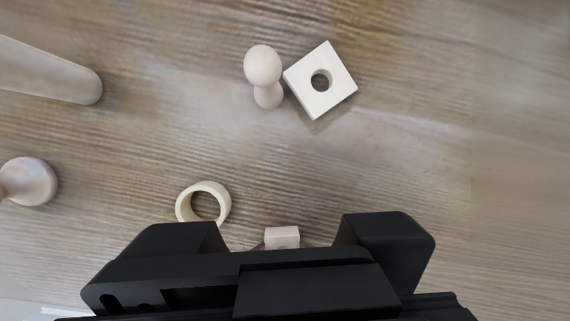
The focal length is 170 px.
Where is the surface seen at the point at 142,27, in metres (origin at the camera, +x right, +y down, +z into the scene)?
(-0.112, -0.104, 0.130)

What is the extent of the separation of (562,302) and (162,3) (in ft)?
1.563

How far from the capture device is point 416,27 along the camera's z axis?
13.7 centimetres

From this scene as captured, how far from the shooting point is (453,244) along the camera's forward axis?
6.39 inches

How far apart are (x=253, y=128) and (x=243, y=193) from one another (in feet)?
0.190

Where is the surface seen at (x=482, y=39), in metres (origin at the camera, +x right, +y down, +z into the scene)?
(0.167, -0.103, 0.140)

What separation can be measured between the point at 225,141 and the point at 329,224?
120 mm

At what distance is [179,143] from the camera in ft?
0.463

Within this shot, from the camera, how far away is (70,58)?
130 mm

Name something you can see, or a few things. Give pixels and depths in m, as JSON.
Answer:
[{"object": "light wooden peg doll", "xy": [262, 60], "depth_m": 0.079}, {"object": "light cylinder", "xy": [77, 83], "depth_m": 0.117}, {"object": "white square plate", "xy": [316, 65], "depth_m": 0.129}, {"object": "light wooden ring", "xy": [184, 215], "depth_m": 0.136}]

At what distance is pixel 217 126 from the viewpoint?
141 millimetres

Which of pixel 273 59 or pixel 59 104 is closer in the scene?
pixel 273 59

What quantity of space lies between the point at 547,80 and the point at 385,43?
0.496ft

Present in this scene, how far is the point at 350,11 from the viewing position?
134 millimetres

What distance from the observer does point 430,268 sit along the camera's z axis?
0.164 metres

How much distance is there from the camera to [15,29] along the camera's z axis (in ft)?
0.416

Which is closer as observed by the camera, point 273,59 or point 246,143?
point 273,59
